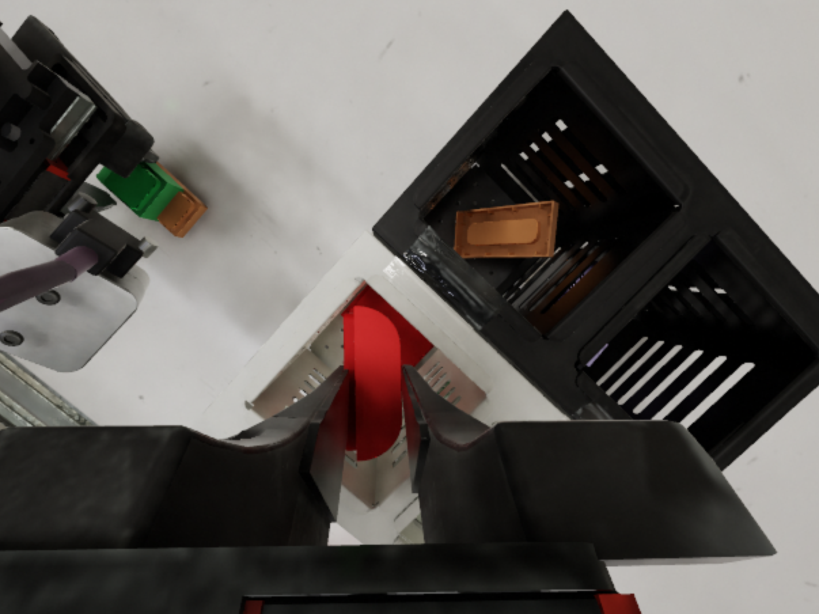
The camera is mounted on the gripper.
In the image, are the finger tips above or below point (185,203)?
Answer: In the image, the finger tips are below point (185,203).
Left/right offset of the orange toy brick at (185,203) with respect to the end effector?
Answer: Something like 14.0 centimeters to the left.
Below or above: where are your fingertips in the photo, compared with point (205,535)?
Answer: The fingertips appear above point (205,535) in the photo.
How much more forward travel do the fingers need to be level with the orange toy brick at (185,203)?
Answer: Estimated 14.5 centimeters.
